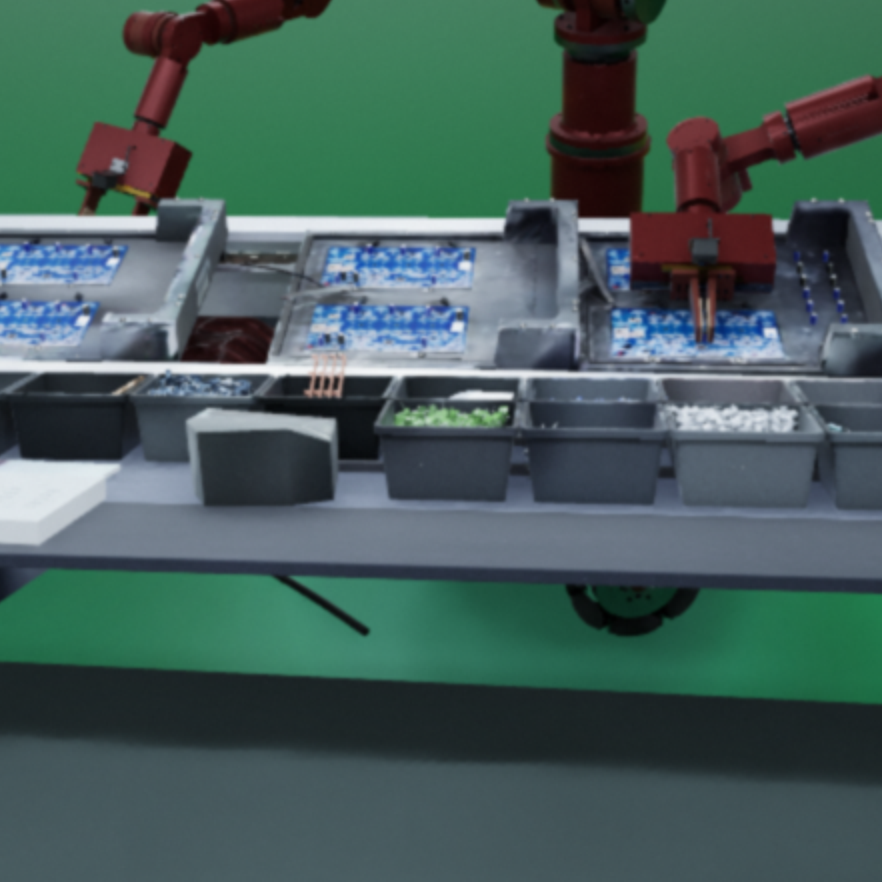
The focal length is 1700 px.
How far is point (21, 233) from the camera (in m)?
2.000
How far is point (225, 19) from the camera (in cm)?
230.9
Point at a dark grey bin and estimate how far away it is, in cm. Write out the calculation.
Pixel: (631, 451)
Edge pixels: (528, 451), (661, 454)
Span in the image = √((661 − 528)² + (454 − 451)²) = 133 px
Actual span ≈ 10.6 cm
Distance = focal length × actual span / span in the image = 1700 × 10.6 / 133 = 135.5 cm
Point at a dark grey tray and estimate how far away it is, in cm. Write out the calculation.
Pixel: (517, 303)
Edge pixels: (290, 285), (578, 285)
Span in the image = 578 − 290 = 288 px
Actual span ≈ 31.6 cm
Distance = focal length × actual span / span in the image = 1700 × 31.6 / 288 = 186.5 cm
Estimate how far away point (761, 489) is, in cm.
135.7
